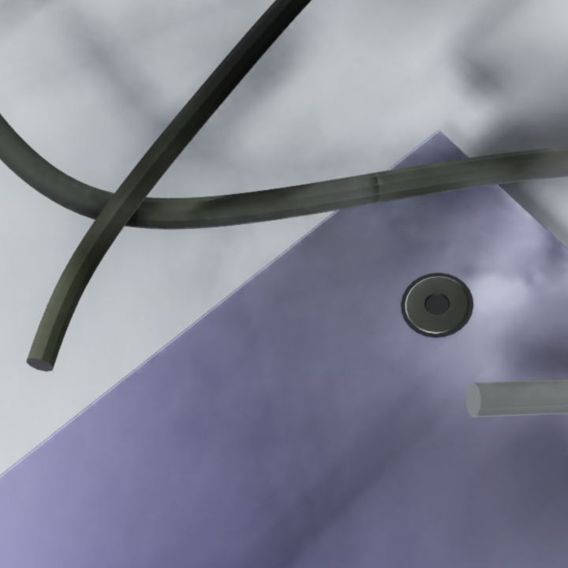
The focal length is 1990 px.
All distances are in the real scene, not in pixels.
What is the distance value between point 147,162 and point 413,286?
0.212 ft

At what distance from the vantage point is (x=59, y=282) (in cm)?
34.9

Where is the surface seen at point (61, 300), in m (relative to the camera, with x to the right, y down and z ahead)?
(-0.039, 0.003, 0.347)

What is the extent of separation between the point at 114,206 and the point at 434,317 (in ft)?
0.23

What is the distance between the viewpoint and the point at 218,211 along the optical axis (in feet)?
1.19

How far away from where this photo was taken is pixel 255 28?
0.36m

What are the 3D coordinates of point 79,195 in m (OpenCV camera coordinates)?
(-0.037, -0.016, 0.364)

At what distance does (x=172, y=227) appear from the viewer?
0.36 m

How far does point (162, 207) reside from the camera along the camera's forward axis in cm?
36.2

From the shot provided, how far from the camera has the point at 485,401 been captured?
1.123 ft

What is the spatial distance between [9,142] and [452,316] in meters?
0.09

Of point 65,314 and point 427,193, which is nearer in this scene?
point 65,314

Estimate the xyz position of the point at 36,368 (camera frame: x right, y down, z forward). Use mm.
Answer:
(-43, 15, 345)

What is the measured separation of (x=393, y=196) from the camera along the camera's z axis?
36.8cm

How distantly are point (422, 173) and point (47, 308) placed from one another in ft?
0.24

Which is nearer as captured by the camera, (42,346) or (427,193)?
(42,346)

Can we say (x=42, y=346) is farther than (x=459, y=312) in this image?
No

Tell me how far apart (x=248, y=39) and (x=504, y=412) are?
8.1 cm

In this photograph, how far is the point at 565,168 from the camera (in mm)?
374

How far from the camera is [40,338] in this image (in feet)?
1.13
